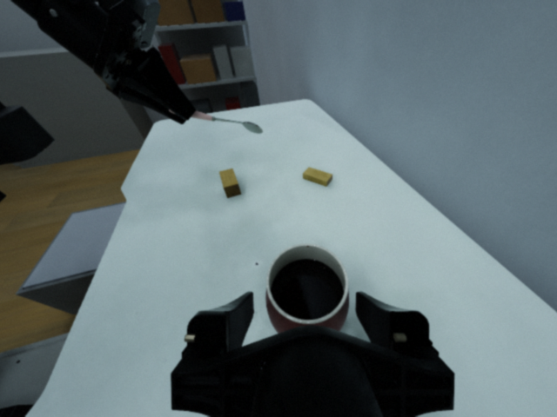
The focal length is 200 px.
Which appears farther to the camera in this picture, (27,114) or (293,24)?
(293,24)

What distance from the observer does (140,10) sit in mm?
252

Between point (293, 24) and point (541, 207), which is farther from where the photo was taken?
point (293, 24)

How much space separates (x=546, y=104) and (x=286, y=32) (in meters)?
1.003

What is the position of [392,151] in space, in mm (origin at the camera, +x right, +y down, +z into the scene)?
(262, -126, 411)

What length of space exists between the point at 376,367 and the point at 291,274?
128 mm

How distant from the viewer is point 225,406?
0.105 meters

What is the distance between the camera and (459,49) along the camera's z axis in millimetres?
244

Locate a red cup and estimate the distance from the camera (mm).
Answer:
(298, 295), 205 mm

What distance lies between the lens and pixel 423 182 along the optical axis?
35.1 centimetres

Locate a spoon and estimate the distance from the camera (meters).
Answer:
[248, 126], 0.357 meters

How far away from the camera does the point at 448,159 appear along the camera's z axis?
29.3 centimetres

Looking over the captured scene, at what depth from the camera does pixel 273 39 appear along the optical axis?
1.107m

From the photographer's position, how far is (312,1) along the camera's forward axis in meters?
0.599

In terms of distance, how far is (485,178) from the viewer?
24.8cm

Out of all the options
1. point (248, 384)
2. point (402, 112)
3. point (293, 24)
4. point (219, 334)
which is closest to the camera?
point (248, 384)

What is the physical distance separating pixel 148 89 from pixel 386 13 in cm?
43.0

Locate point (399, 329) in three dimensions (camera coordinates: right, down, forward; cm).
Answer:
(7.8, 7.6, 11.5)

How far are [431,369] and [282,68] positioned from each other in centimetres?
130.4

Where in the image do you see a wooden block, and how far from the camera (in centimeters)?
(308,174), 41.0 centimeters
